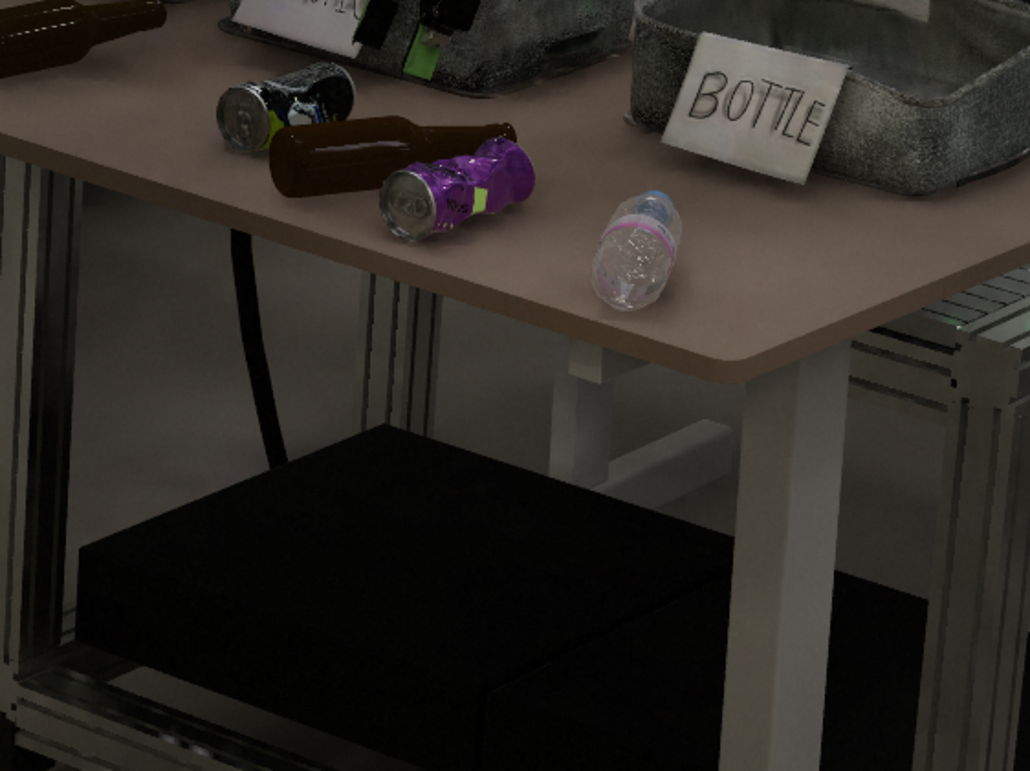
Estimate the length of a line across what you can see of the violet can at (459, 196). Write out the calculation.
Actual span ≈ 4.6 cm
Opposite edges: (447, 159), (466, 217)
Apparent span = √((466 - 447)² + (217 - 159)²) = 61 px
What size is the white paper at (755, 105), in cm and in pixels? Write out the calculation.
Actual span ≈ 9.6 cm
Opposite edges: (737, 166), (773, 47)
Apparent span = √((773 - 737)² + (166 - 47)²) = 124 px
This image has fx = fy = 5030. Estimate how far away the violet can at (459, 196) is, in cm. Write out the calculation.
Distance from the camera = focal length × actual span / apparent span = 5030 × 4.6 / 61 = 379.3 cm
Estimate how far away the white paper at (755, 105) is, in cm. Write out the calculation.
Distance from the camera = focal length × actual span / apparent span = 5030 × 9.6 / 124 = 389.4 cm
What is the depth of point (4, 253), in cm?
455.0
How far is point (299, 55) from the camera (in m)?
4.082
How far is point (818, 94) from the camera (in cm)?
381.8
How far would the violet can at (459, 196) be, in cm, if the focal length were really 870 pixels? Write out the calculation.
Distance from the camera = focal length × actual span / apparent span = 870 × 4.6 / 61 = 65.6 cm
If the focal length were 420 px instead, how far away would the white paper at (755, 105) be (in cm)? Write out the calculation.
Distance from the camera = focal length × actual span / apparent span = 420 × 9.6 / 124 = 32.5 cm
